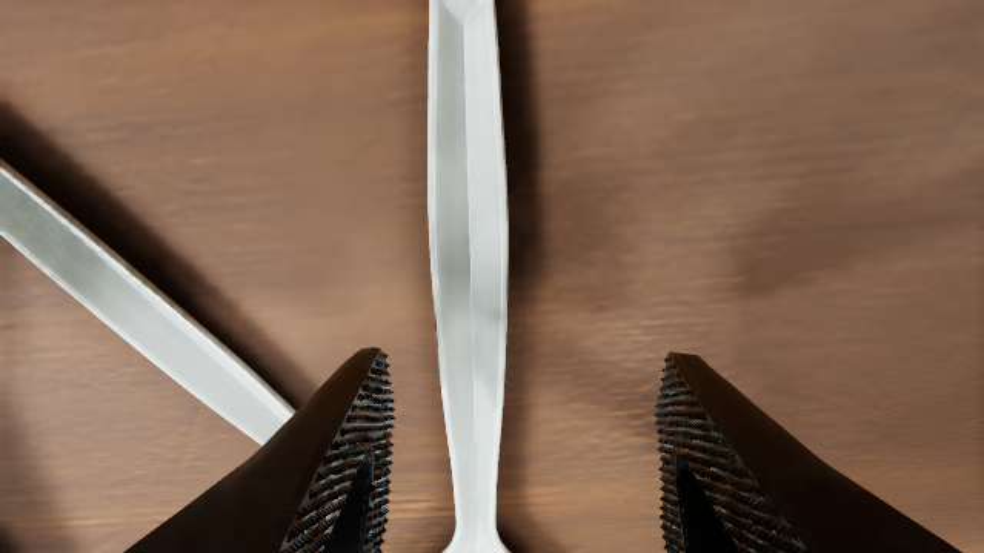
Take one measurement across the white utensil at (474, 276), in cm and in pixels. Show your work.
Real size: about 1.1 cm
Edges: (432, 276), (508, 276)
Size in pixels = 508 - 432 = 76 px
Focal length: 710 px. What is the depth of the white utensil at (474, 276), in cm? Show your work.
Distance = focal length * real size / size in pixels = 710 * 1.1 / 76 = 10.3 cm
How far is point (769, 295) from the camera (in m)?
0.11
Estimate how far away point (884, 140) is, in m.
0.10
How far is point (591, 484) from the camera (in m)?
0.14
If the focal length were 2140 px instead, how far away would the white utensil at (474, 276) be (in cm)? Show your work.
Distance = focal length * real size / size in pixels = 2140 * 1.1 / 76 = 31.0 cm
